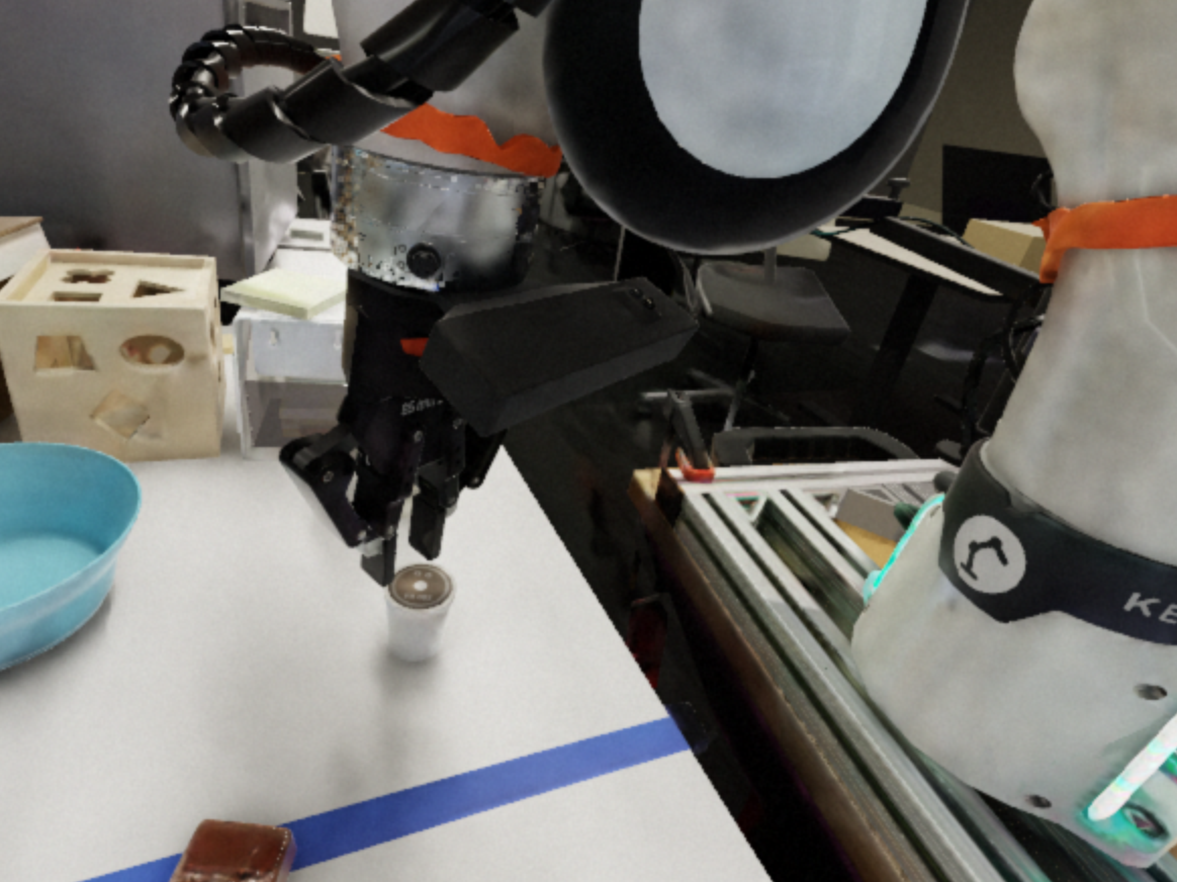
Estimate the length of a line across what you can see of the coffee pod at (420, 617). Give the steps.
Actual span ~ 6.2 cm
Opposite edges: (420, 562), (420, 660)
Span in pixels = 660 - 562 = 98 px
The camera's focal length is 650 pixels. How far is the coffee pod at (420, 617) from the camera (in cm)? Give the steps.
Distance from the camera = focal length * actual span / span in pixels = 650 * 6.2 / 98 = 41.1 cm
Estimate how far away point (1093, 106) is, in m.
0.264
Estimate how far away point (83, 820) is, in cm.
31.3
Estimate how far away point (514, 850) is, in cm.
33.0
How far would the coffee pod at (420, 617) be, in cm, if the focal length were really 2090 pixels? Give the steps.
Distance from the camera = focal length * actual span / span in pixels = 2090 * 6.2 / 98 = 132.2 cm
